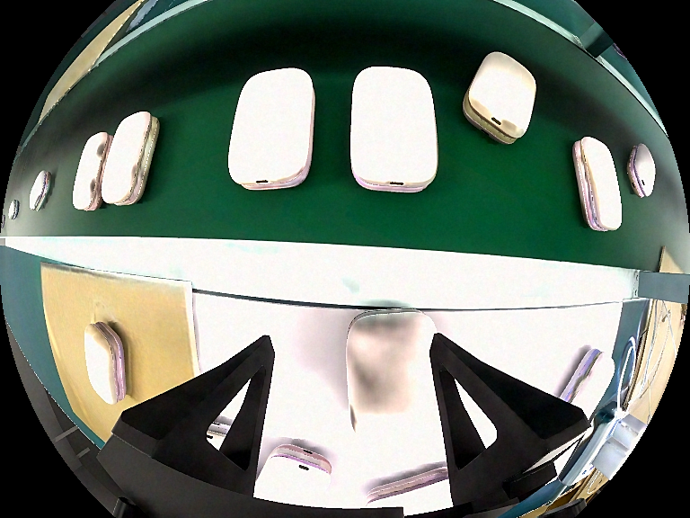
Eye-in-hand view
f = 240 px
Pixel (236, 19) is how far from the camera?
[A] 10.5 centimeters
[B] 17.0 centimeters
B
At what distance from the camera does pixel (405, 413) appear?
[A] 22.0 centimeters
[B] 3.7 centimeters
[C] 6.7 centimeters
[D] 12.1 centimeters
D
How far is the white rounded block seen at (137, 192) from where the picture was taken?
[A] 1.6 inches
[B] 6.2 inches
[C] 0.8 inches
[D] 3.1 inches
B
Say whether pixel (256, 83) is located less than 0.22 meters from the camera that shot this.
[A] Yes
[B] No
A
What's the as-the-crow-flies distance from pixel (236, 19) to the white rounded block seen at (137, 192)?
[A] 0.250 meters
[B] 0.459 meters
A
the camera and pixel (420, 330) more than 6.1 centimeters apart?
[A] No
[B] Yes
B
